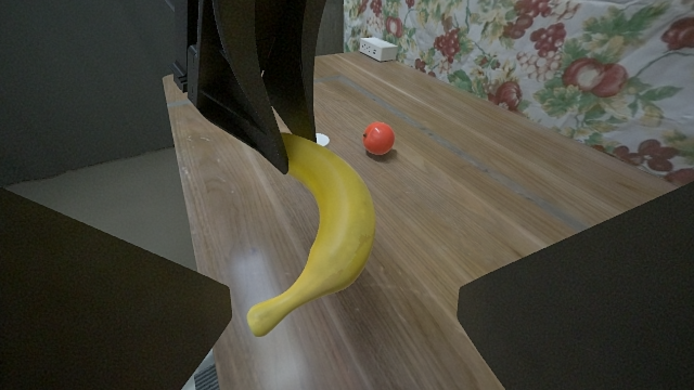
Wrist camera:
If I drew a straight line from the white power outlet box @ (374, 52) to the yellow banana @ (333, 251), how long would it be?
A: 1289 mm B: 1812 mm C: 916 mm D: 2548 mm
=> C
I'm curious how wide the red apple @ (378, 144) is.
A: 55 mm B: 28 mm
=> A
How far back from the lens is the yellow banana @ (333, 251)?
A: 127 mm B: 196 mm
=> A
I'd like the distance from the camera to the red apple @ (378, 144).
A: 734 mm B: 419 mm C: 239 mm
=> B
